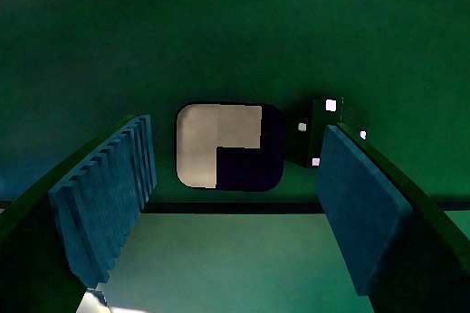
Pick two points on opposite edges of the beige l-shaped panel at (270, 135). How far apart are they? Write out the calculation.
True size ~ 3.4 cm
Opposite edges: (270, 105), (272, 188)
Size in the image = sqrt((272 - 270)**2 + (188 - 105)**2) = 83 px
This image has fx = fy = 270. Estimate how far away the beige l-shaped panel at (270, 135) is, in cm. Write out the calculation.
Distance = focal length * true size / size in the image = 270 * 3.4 / 83 = 11.1 cm
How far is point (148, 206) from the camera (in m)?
0.109
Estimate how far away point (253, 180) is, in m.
0.108
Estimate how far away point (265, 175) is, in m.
0.107
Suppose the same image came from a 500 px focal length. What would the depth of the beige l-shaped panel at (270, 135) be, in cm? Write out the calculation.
Distance = focal length * true size / size in the image = 500 * 3.4 / 83 = 20.5 cm
